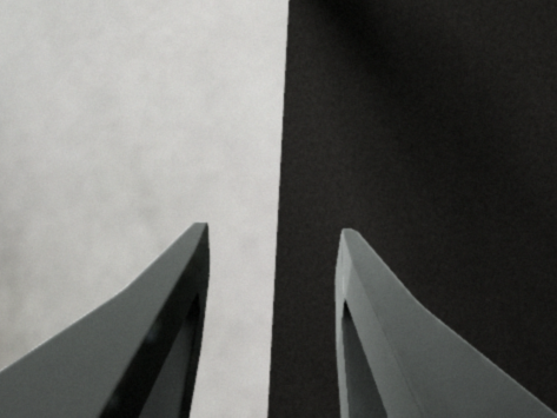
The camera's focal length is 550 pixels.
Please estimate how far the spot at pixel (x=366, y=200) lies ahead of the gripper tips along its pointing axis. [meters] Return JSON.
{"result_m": 0.297}
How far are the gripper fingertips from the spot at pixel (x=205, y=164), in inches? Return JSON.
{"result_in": 15.9}
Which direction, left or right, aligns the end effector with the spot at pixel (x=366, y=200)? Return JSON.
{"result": "right"}
